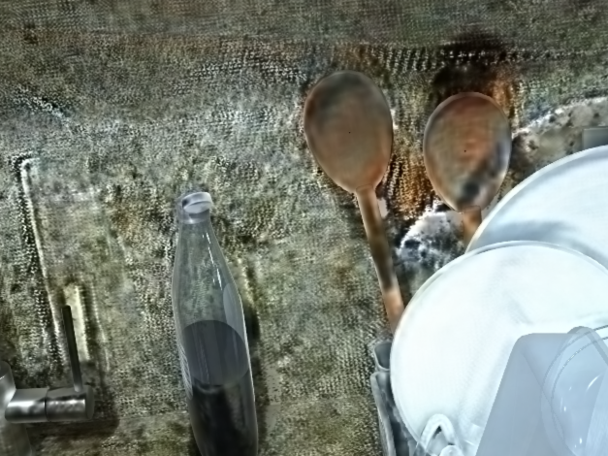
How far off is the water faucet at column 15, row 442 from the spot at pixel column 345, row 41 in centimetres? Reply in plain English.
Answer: Roughly 48.7 cm in a straight line.
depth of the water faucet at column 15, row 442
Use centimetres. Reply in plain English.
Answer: Close to 82.9 cm.
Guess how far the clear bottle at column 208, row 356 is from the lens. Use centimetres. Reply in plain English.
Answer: Looks like 75.1 cm.
